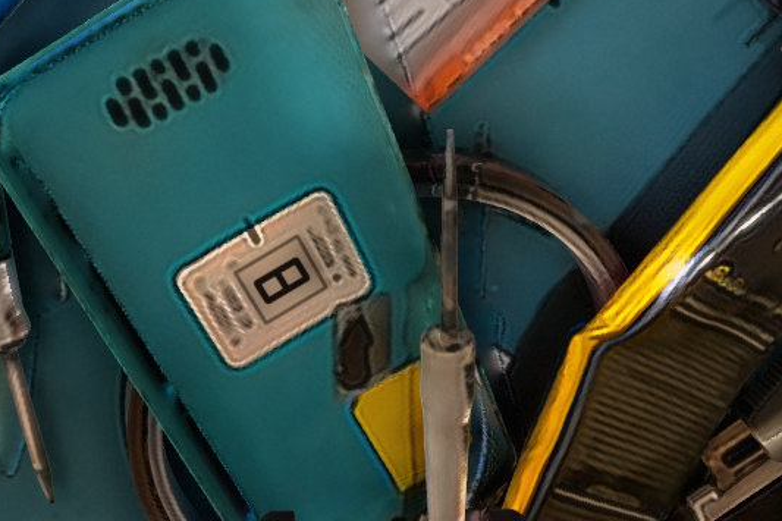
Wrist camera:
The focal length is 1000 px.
in-plane offset from the tool axis to the brown ring seen at (537, 200): 2.4cm to the right, 1.2cm up
lateral correction for the point at (625, 411): 4.1cm to the right
the brown ring seen at (537, 200) forward separation from fingertips along the gripper's pointing direction: 6.2cm
lateral gap from the jaws to the white screwdriver seen at (440, 341): 0.9cm to the right
the point at (402, 294) side-to-side offset from the jaws: 0.3cm to the right
